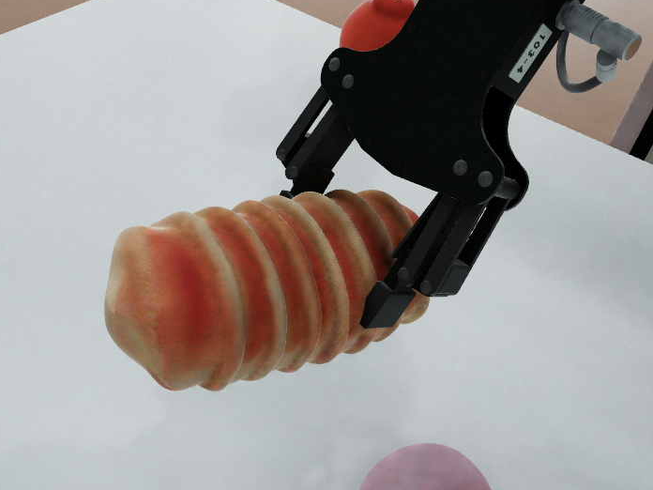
Q: Need depth of the orange brown striped bread @ (x=323, y=251) from the camera.
A: I'd estimate 0.239 metres.
Q: Report the depth value at the spot at pixel (x=323, y=141).
A: The camera is 0.269 metres from the spot at pixel (x=323, y=141).
Q: ok so the spot at pixel (x=356, y=133) and the spot at pixel (x=202, y=269), which one is further away from the camera in this shot
A: My answer is the spot at pixel (x=356, y=133).
